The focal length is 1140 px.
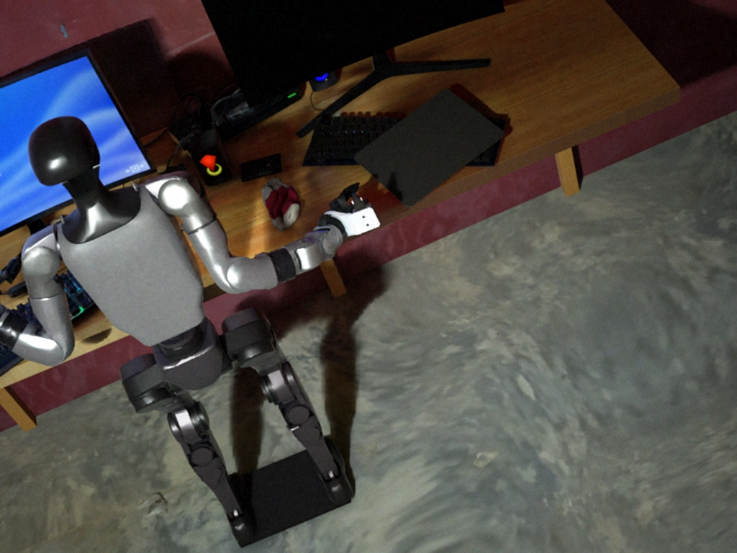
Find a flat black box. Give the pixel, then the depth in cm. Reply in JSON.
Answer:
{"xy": [255, 165], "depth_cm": 257.4}

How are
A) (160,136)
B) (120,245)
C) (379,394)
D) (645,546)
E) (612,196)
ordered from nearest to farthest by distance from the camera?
(120,245), (645,546), (160,136), (379,394), (612,196)

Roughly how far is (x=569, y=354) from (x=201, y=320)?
111.6 centimetres

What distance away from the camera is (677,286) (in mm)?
2982

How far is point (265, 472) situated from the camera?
9.629 ft

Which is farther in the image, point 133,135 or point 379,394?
point 379,394

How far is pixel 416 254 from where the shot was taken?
10.860 ft

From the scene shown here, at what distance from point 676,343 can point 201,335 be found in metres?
1.248

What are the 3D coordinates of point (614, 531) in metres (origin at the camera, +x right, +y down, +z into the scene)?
(0.557, 0.578, 2.592)

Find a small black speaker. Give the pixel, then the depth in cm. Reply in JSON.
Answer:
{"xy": [211, 154], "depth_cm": 252.4}

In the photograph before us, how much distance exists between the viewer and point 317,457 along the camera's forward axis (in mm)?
2775

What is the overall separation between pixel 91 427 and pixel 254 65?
1266mm

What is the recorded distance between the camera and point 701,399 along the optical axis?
2.748 m

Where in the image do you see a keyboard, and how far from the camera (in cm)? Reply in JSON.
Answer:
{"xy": [345, 142], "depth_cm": 253.4}

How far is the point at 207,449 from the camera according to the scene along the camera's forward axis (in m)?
2.679

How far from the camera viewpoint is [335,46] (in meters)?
2.538

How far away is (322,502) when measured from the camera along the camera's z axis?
9.284 feet

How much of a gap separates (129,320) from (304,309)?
116.2 cm

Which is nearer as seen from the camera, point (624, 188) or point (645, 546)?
point (645, 546)

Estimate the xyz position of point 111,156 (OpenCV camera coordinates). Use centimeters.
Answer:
(-55.3, -25.7, 245.8)
